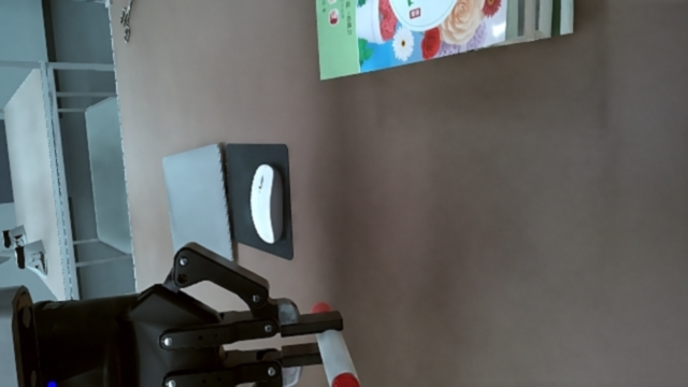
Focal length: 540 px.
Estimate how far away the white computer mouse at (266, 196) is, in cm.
77.8
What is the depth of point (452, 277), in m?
0.51
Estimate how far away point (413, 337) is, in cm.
56.6
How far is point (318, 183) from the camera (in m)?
0.68
